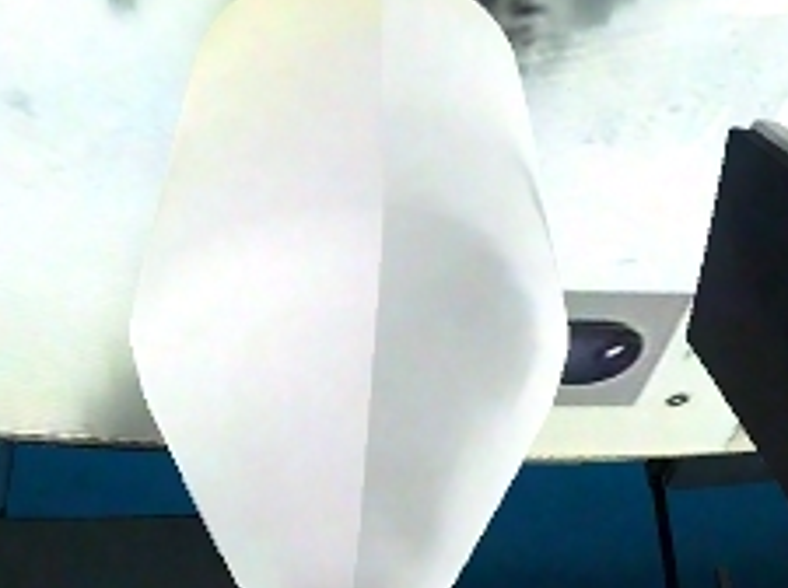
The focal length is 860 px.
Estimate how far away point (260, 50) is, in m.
0.149
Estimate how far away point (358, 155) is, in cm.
12.5
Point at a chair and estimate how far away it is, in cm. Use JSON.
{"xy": [75, 561], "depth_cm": 67.9}
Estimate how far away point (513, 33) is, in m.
0.186
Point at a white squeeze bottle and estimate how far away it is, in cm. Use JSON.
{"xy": [383, 239], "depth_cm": 11.6}
